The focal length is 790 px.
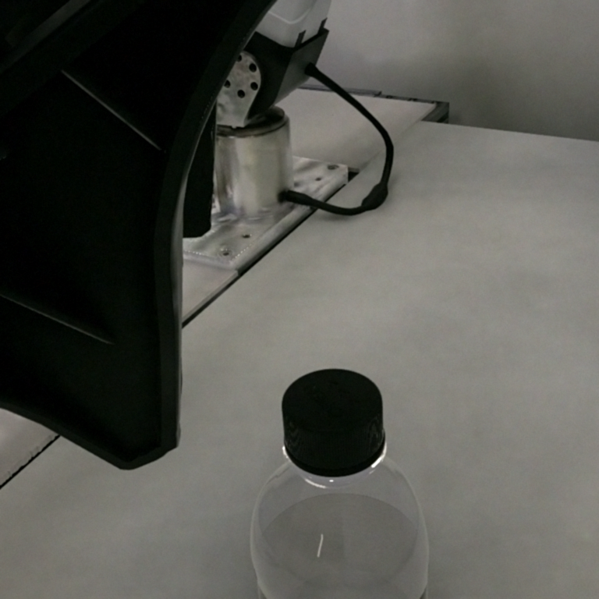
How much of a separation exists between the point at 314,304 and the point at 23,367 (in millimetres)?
424

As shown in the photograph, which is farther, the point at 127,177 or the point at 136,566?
the point at 136,566

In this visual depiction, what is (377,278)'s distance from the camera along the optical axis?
0.591 m

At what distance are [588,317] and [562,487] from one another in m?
0.163

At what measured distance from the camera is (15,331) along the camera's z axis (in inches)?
5.62

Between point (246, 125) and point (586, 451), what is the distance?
14.17 inches

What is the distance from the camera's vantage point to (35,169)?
0.403 feet

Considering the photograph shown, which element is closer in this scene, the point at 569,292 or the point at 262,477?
the point at 262,477

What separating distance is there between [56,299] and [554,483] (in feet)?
1.105

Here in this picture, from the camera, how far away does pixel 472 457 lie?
16.84 inches

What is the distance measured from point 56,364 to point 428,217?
550mm

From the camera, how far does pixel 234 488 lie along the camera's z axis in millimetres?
420

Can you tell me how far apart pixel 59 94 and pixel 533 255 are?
21.01 inches

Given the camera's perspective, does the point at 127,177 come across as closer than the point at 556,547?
Yes

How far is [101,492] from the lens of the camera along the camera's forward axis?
425 mm

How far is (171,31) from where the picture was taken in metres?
0.111

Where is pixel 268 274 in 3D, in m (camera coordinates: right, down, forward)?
(-0.024, -0.019, 0.607)

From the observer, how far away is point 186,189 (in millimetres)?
231

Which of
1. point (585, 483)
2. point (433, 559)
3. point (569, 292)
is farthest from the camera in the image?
point (569, 292)

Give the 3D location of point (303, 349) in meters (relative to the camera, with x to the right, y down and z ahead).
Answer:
(0.002, 0.033, 0.522)

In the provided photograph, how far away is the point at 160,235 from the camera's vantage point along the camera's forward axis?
0.385ft

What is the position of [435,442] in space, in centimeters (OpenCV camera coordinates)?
(7.6, 8.0, 43.9)

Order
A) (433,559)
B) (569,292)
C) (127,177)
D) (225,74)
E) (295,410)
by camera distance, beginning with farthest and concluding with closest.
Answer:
(569,292)
(433,559)
(295,410)
(127,177)
(225,74)
